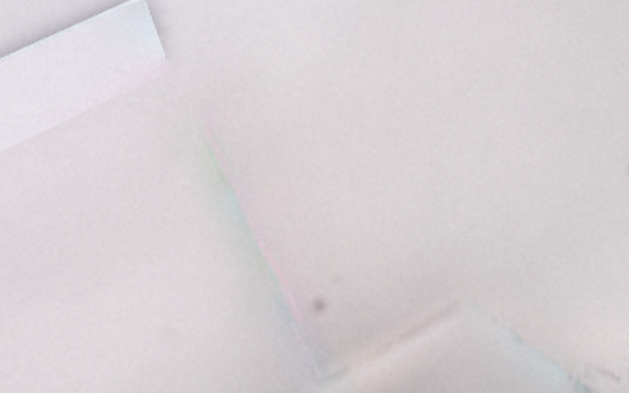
Work out how far the surface at (137,41) is from the camera's viewpoint. Use m. Reply in plain English.

0.683 metres from the camera.

camera to the surface at (91,64) distance pls
Use m. Reply in plain English.

0.675 metres.

how far the surface at (2,125) from the surface at (137,41)
Use m. Reply in plain English.

Best guess: 0.073 metres.

Estimate the real-world distance between the surface at (64,107) and the surface at (88,88). Use m. Reply in plain English.

Roughly 0.014 metres in a straight line.

How far is the surface at (88,88) from where the picture was taken? Use m. Reply in plain English.

I'd estimate 0.678 metres.

dist the surface at (152,46) to the surface at (91,64)? Use m. Reply in plain English.

The distance is about 0.030 metres.

How far is the surface at (64,107) from where the picture was taken? Use m. Reply in plain English.

The camera is 0.675 metres from the surface at (64,107).

How far away from the viewer does the surface at (2,125) sit? Use m. Reply in plain English.

About 0.664 metres.

